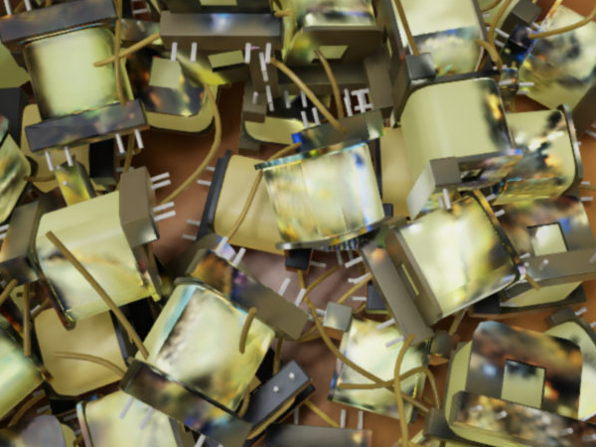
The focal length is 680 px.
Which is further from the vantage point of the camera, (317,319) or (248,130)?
(248,130)

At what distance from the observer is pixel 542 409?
84mm

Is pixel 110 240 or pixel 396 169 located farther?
pixel 396 169

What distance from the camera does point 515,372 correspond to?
0.282ft

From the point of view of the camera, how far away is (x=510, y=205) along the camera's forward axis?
0.107 metres

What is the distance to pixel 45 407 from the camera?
0.111 meters

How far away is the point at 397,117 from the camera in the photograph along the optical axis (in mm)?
106

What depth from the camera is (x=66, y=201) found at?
0.341 feet

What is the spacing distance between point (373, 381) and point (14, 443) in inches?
2.10

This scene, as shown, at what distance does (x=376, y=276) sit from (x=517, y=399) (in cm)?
2.6

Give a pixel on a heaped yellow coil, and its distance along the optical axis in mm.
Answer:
[537,379], 86 mm

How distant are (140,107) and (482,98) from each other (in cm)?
4.9

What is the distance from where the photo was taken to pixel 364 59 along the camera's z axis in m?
0.110

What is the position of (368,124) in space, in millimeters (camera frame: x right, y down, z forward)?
(10, -14, 96)

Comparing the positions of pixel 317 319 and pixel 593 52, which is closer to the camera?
pixel 317 319

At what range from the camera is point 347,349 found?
0.101 m

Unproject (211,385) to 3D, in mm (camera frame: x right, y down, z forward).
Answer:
(-11, 20, 84)

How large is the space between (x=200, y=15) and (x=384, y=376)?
5.8cm
